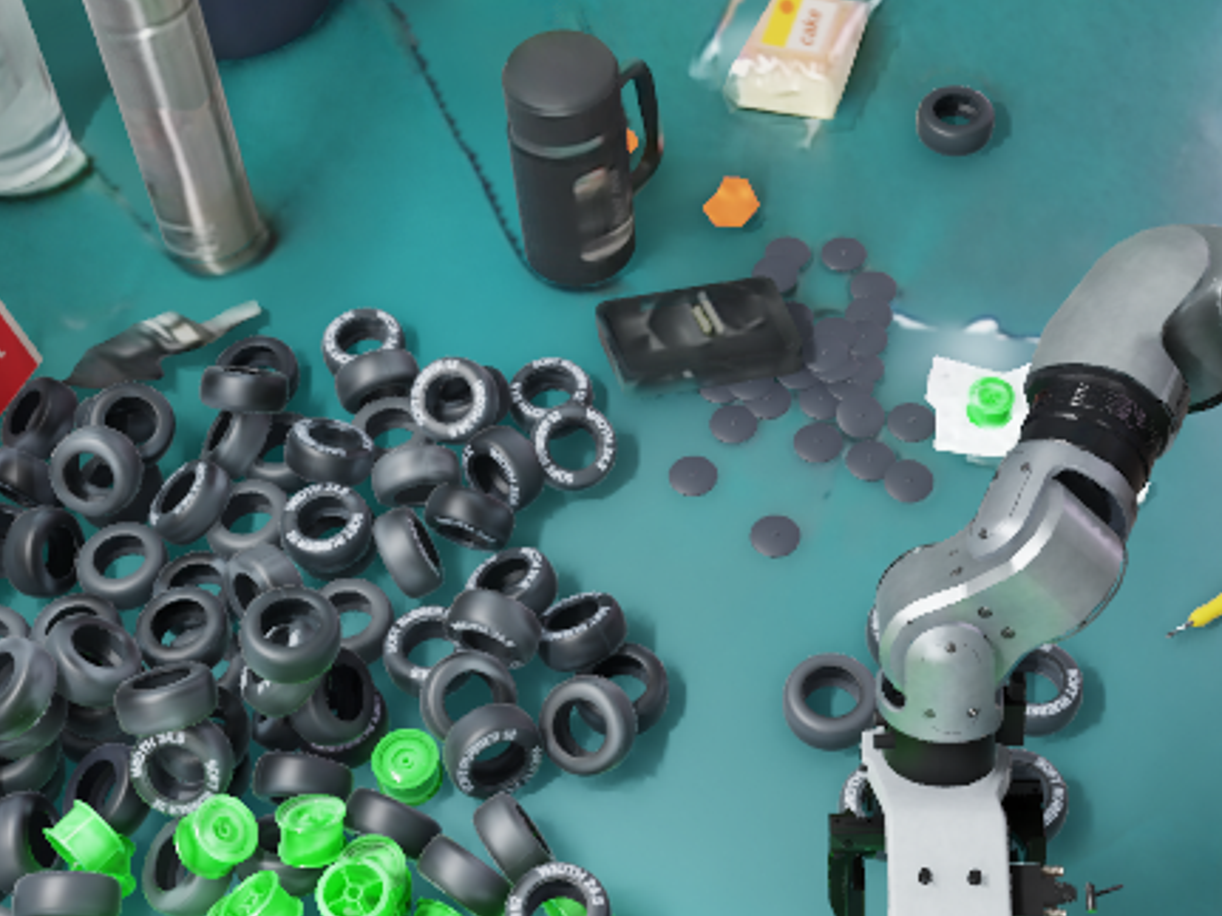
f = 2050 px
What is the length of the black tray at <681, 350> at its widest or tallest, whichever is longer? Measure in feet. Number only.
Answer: 0.4
